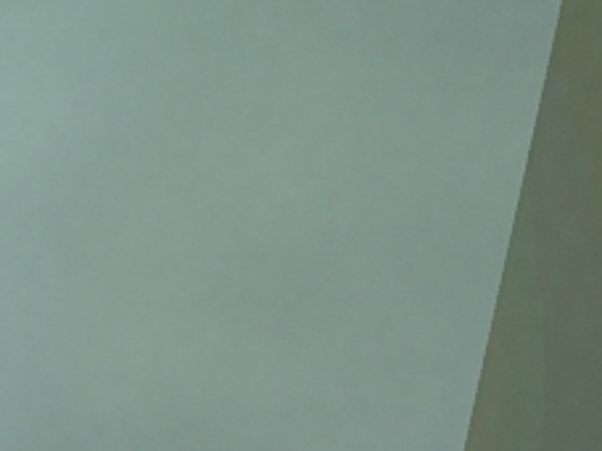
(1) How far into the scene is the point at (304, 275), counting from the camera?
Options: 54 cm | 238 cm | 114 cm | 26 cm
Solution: 238 cm
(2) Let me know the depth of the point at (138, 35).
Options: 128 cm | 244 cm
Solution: 244 cm
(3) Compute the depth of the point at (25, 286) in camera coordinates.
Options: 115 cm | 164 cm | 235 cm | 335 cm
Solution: 235 cm
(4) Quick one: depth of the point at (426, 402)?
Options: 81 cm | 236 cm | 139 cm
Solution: 236 cm
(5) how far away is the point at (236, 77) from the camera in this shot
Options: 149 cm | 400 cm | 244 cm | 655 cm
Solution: 244 cm
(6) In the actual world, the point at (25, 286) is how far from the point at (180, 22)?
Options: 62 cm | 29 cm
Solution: 29 cm
